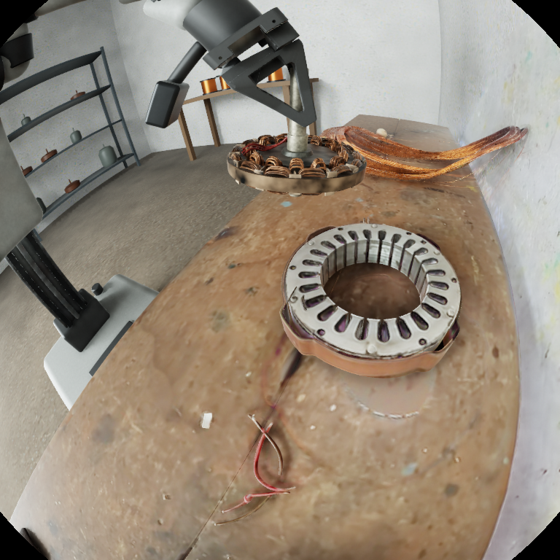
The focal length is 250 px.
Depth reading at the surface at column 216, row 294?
23 centimetres
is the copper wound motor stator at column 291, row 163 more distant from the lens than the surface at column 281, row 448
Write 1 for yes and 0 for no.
1
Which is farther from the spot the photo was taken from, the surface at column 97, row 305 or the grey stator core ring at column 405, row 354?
the surface at column 97, row 305
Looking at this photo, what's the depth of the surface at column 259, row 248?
26 centimetres
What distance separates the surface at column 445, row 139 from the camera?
52 centimetres
